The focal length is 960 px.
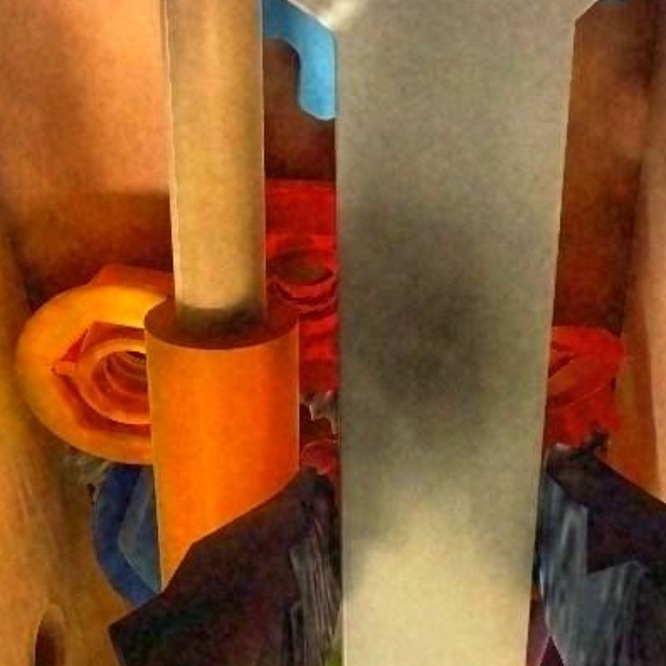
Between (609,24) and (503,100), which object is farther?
(609,24)

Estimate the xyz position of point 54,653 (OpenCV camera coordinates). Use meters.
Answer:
(-0.046, 0.053, 0.163)

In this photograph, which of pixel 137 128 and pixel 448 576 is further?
pixel 137 128

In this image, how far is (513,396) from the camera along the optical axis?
9.2 cm

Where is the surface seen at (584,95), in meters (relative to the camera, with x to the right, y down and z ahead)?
(0.035, -0.033, 0.131)

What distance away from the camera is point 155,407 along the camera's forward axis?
122 mm

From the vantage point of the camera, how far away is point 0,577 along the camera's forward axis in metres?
0.139

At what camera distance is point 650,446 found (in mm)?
141

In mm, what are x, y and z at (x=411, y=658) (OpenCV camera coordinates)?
(9, 35, 105)

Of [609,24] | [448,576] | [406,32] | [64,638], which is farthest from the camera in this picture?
[64,638]

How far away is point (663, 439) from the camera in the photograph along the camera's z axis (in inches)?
5.24

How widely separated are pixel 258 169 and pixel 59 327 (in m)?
0.045

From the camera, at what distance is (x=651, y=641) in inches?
3.00

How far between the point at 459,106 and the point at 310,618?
4.8 cm

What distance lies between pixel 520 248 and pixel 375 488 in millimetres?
28

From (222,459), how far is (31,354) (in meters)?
0.040

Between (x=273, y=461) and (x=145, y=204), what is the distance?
4.5cm

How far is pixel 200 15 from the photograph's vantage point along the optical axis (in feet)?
0.337

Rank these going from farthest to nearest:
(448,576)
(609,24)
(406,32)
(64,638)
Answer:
1. (64,638)
2. (609,24)
3. (448,576)
4. (406,32)

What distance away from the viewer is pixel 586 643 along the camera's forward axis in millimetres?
86

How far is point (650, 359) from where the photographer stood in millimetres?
138

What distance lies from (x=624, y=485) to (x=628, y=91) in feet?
0.204

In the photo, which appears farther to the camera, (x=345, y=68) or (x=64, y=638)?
(x=64, y=638)
